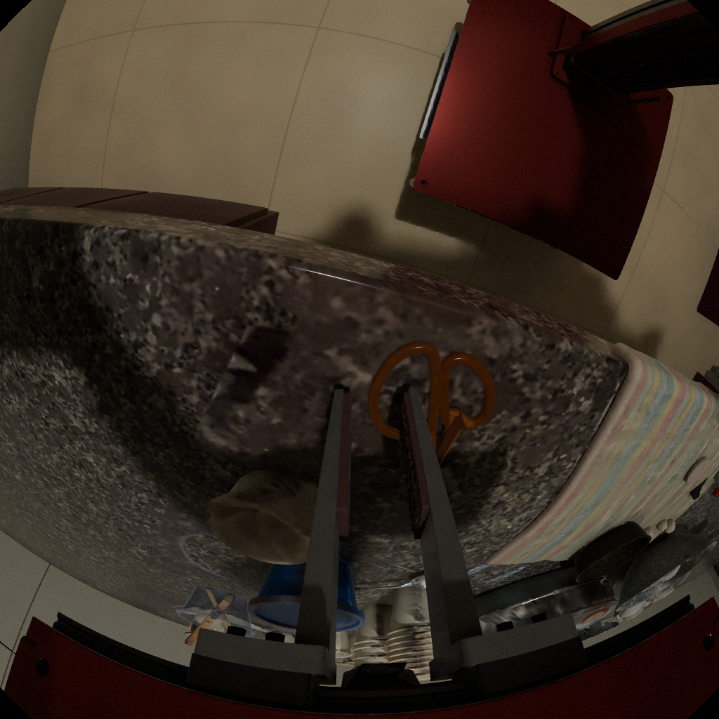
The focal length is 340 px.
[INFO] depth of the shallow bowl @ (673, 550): 23.3 cm
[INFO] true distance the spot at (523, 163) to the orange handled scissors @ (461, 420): 63.8 cm
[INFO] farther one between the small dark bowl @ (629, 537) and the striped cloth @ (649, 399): the small dark bowl
